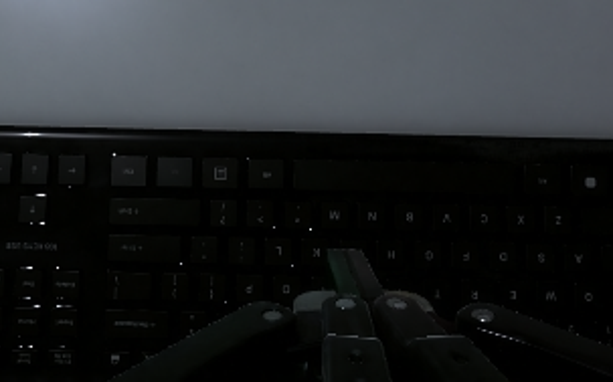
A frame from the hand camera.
i need the depth for the point at (276,209)
Answer in centimeters. Tell me briefly.
Around 26.7 cm.

I'd like the distance from the camera to the point at (571,9). Answer in centimeters. Answer in a sentence.
It's roughly 29.9 cm from the lens.

Guess how far the point at (27,362) is from the lens. Answer in centimeters. Answer in a sentence.
It's roughly 24.5 cm from the lens.

